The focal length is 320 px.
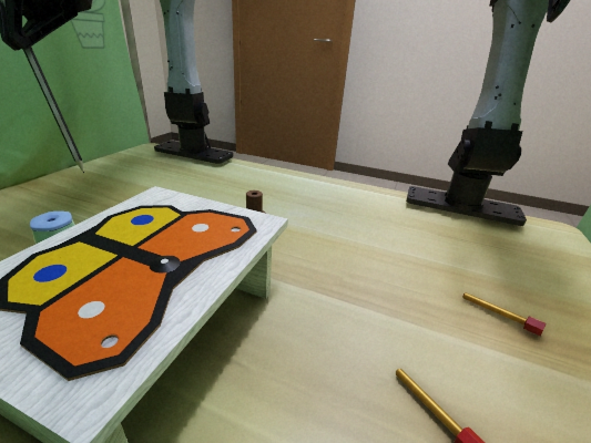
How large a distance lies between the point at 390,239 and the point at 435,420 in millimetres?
286

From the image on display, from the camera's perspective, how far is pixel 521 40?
0.490 m

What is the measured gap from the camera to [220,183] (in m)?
0.676

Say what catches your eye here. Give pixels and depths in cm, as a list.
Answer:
- butterfly (161, 240): 29.3 cm
- pin (533, 328): 35.7 cm

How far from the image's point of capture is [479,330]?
0.365 meters

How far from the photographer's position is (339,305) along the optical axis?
15.11 inches

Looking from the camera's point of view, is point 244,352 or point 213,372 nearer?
point 213,372

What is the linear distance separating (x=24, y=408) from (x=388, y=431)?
248mm

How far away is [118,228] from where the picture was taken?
12.07 inches

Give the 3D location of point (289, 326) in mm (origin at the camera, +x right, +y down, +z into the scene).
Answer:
(-7, 114, 350)

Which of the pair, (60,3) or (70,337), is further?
(60,3)

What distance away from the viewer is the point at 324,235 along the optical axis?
1.705 ft

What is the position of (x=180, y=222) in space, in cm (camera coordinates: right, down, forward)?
(-11.9, 0.1, 32.5)

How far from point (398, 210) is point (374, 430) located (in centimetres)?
42.0

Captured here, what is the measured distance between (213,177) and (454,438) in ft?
1.967

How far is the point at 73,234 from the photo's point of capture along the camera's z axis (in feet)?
0.980

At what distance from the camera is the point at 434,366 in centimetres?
32.0
